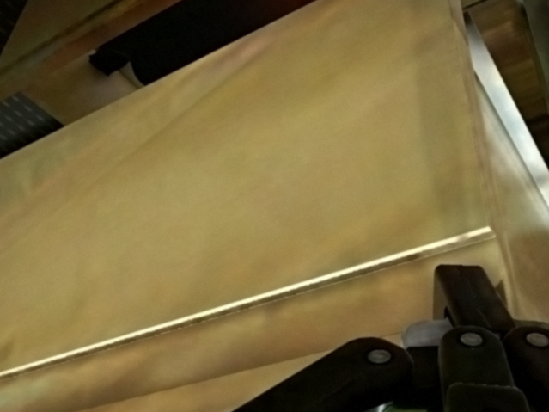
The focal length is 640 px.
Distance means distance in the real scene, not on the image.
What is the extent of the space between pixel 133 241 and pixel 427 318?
0.482 ft

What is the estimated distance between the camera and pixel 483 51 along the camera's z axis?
0.977ft

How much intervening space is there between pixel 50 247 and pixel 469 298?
23.8cm

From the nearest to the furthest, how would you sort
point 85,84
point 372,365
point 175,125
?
point 372,365
point 175,125
point 85,84

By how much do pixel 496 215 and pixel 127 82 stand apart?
88.6 cm

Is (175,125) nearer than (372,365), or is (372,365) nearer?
(372,365)

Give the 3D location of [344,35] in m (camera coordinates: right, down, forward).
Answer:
(0.031, -0.076, 0.281)

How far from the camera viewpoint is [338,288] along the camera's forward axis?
0.211 meters

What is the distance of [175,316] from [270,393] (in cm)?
14.2

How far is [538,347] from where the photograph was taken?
0.387ft

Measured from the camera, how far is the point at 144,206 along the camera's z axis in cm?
29.7

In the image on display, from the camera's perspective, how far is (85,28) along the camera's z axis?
722mm

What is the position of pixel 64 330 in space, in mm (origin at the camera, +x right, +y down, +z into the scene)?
(-88, 52, 280)

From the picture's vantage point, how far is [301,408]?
10.2cm

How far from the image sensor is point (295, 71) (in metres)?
0.287

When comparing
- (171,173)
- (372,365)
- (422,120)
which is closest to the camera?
(372,365)

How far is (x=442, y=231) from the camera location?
7.60 inches

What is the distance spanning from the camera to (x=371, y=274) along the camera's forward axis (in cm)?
20.7

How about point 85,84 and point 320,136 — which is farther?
point 85,84

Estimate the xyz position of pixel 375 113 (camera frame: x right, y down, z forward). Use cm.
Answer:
(3.8, -3.5, 24.0)

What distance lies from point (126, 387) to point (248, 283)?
6.2 centimetres

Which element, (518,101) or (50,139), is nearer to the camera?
(50,139)

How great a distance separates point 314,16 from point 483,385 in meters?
0.238
